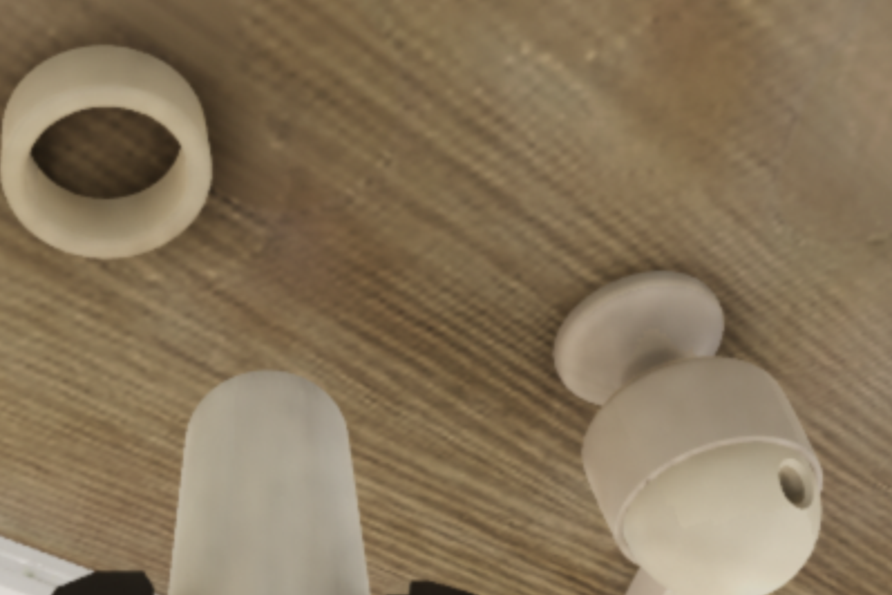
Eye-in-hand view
Query: Grasp planning: width of the light wooden ring at pixel x=79, y=218, in m?
Result: 0.040 m
Query: Judging from the image, how far is the tall thick wooden cylinder at pixel x=278, y=515 from the light wooden ring at pixel x=79, y=218, in m?
Result: 0.112 m
Query: Depth estimate for the wooden egg cup at pixel x=624, y=325, please. Report lengths in m.
Result: 0.319 m
